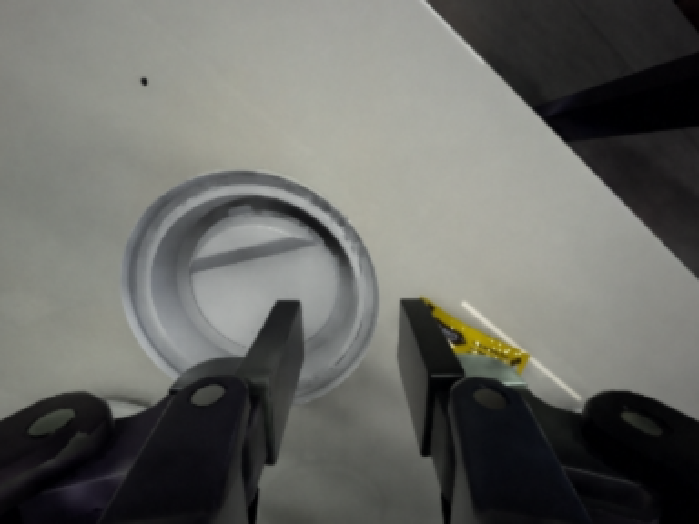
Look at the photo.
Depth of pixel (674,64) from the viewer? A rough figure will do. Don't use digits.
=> Seventeen inches.
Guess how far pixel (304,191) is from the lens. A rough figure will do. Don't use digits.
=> Four inches.
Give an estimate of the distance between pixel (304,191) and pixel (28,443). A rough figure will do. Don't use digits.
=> Three inches.
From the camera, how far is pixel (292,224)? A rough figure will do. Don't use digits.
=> Four inches.
